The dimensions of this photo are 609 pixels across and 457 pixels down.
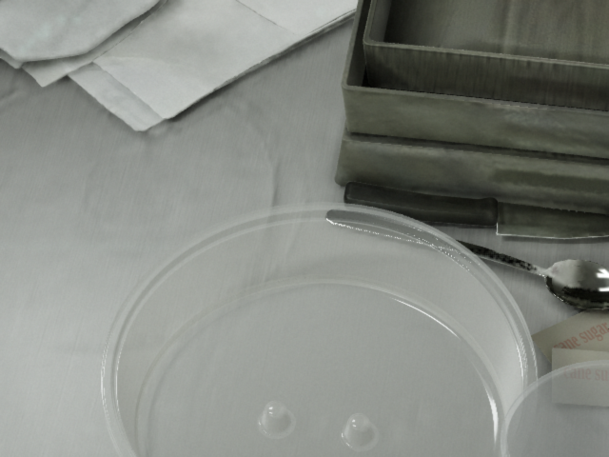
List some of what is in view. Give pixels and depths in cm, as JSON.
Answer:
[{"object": "kitchen knife", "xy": [476, 214], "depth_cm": 143.6}, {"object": "long spoon", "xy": [592, 278], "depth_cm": 141.3}]

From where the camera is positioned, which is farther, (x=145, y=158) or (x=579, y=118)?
(x=145, y=158)

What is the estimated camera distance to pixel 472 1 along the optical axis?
150.1 cm

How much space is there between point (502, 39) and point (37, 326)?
14.30 inches

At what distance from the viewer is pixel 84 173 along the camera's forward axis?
148.1cm

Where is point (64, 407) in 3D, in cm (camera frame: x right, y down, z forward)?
(-14.7, 11.0, 135.5)

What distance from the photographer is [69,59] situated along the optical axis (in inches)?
60.69

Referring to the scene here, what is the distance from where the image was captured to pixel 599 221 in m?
1.44

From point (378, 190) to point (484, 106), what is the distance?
0.320 feet

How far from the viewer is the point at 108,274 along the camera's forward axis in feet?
4.67

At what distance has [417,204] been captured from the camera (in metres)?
1.44

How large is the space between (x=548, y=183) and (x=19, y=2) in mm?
400

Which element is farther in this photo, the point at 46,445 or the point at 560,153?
the point at 560,153

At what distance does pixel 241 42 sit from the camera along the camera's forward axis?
1551mm

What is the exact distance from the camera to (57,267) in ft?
4.68

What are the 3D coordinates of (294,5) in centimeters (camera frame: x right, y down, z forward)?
(-0.7, -15.9, 157.1)

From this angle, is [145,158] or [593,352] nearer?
[593,352]

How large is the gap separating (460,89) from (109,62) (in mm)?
257
